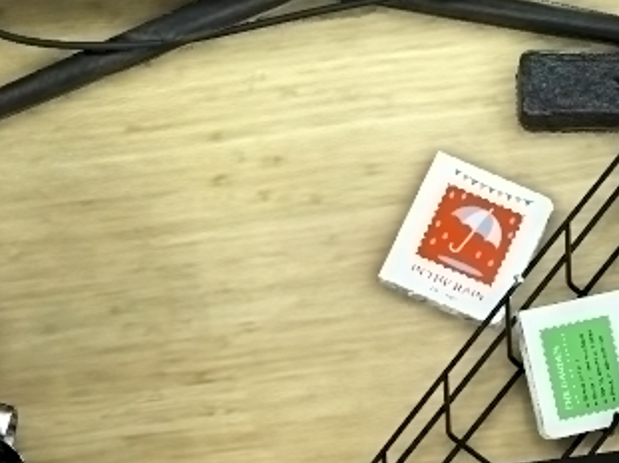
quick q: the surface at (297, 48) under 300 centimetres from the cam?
no
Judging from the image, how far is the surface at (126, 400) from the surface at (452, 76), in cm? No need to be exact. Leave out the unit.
32
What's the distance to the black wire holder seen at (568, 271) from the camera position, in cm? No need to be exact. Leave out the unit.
386
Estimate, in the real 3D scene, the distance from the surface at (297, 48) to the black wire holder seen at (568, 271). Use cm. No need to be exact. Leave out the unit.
25
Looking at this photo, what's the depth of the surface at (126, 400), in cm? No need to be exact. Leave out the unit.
386
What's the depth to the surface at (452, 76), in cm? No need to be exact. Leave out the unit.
394
